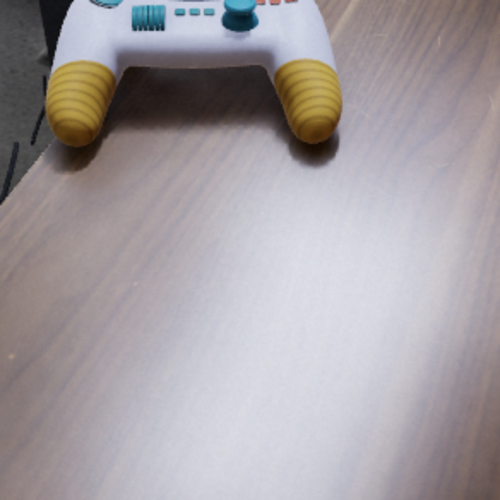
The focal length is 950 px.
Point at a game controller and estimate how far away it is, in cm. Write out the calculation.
Location: (136, 28)
Opposite edges: (53, 61), (333, 57)
Span in pixels = sqrt((333 - 53)^2 + (61 - 57)^2) = 280 px
Physical span ≈ 15.0 cm
Distance = focal length * physical span / span in pixels = 950 * 15.0 / 280 = 50.9 cm
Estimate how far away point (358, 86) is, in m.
0.561
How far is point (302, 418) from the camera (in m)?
0.412
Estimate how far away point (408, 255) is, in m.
0.476
